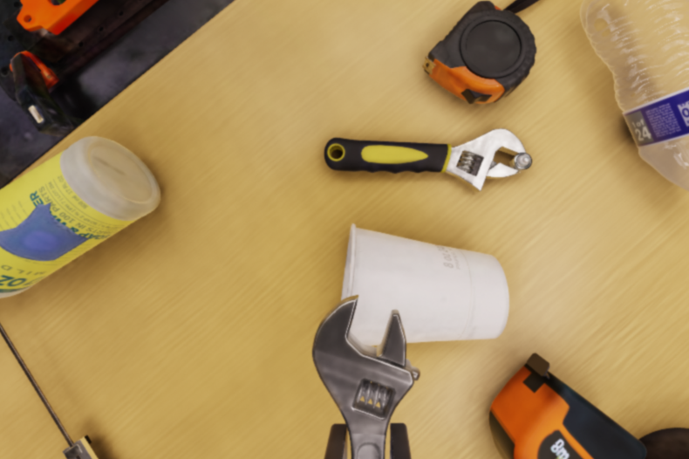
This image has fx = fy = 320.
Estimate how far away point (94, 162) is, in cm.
22.2
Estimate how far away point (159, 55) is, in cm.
32.9
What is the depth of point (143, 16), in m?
0.328
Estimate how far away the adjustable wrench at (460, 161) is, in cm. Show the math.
Actual size ≈ 16.0 cm
Edge pixels: (331, 169), (530, 157)
Size in pixels = √((530 - 331)² + (169 - 157)²) = 199 px
Depth = focal length · actual size / size in pixels = 320 · 16.0 / 199 = 25.7 cm
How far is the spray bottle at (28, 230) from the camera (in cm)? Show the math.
Actual size ≈ 6.8 cm
Edge pixels: (2, 188), (54, 271)
Size in pixels = √((54 - 2)² + (271 - 188)²) = 98 px
Depth = focal length · actual size / size in pixels = 320 · 6.8 / 98 = 22.2 cm
